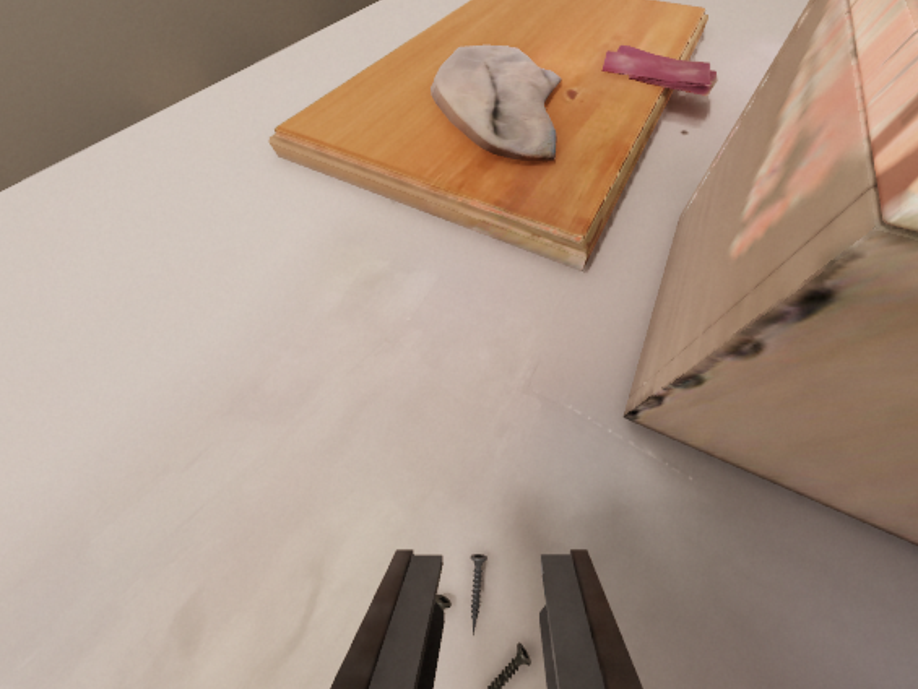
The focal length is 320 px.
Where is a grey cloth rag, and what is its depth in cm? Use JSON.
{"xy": [501, 116], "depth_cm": 24.9}
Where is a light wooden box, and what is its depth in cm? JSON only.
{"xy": [839, 307], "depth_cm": 6.7}
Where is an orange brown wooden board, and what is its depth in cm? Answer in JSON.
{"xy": [460, 181], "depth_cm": 22.9}
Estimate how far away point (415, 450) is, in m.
0.162
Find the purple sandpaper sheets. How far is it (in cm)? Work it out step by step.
Pixel: (676, 77)
Opposite edges: (606, 58), (717, 81)
Size in the image = √((717 - 606)² + (81 - 58)²) = 113 px
Physical size ≈ 10.6 cm
Distance from the camera = focal length × physical size / size in the image = 320 × 10.6 / 113 = 30.0 cm
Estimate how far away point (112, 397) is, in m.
0.178
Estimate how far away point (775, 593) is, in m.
0.133
